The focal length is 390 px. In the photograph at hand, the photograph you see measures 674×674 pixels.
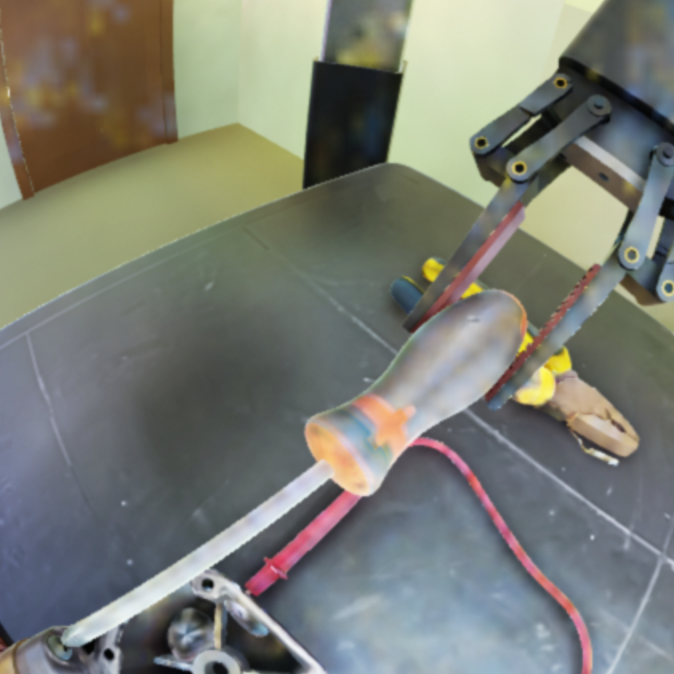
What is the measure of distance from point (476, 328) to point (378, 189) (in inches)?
9.86

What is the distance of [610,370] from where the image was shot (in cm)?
22.4

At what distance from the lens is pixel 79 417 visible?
0.180 meters

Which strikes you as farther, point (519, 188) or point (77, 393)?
point (77, 393)

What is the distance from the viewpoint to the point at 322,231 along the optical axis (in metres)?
0.297

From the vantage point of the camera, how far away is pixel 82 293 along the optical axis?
234mm

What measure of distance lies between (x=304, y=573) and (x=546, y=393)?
0.154 m

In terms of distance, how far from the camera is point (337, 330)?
0.770 ft

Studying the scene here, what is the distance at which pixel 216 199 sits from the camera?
160.9 centimetres

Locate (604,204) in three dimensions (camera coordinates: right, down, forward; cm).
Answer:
(79.1, -37.9, 92.0)

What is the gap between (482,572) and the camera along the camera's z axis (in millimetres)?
148

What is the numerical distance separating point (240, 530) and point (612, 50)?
0.222m

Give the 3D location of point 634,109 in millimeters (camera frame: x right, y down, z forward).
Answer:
(121, -91, 107)

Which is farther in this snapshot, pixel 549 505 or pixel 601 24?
pixel 549 505

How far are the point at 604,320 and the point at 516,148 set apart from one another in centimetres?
17.9

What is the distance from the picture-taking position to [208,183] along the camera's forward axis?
169.5cm

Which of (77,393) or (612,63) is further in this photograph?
(77,393)
